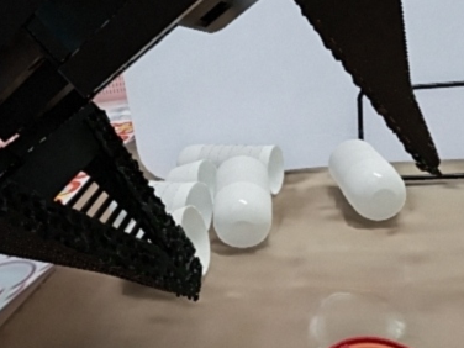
How wide is the white cylindrical container at pixel [388, 196], so I know how far to open the claw? Use centimeters.

Roughly 4.6 cm.

Say which is more distant from the camera: the white cylindrical container at pixel [388, 196] or the black wire stand at pixel [430, 85].

The black wire stand.

Now find how far the white cylindrical container at pixel [388, 196] is from the black wire stand at pixel [430, 85]. Use centimeters.

Roughly 15.0 cm.

